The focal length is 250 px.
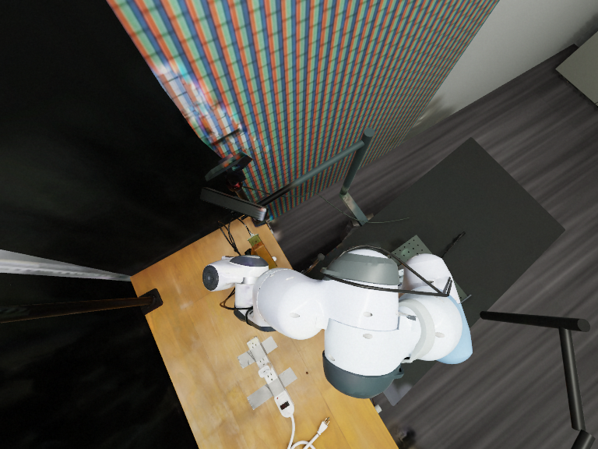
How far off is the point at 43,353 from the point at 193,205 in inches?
21.21

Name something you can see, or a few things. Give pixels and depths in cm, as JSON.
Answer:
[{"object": "white power strip", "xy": [278, 400], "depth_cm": 88.4}]

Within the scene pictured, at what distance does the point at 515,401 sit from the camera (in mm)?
1558

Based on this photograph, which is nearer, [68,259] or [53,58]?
[53,58]

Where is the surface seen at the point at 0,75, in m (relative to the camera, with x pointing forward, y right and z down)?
(0.341, -0.410, -0.205)

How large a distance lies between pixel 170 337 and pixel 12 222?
0.635 meters

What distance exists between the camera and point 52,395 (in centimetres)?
58.4

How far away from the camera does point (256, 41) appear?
23.61 inches

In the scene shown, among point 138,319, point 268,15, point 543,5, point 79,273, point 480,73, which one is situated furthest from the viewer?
point 480,73

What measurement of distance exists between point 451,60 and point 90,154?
156.4cm

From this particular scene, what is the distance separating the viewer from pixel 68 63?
0.368 meters

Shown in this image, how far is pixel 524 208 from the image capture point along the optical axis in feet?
3.612

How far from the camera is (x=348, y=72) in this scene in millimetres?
886

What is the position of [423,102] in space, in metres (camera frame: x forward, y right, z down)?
(1.524, 0.762, -0.748)

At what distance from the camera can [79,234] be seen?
26.32 inches

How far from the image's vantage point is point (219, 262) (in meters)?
0.699

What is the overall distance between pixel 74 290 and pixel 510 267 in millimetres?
1606

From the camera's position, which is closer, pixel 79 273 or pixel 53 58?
pixel 53 58
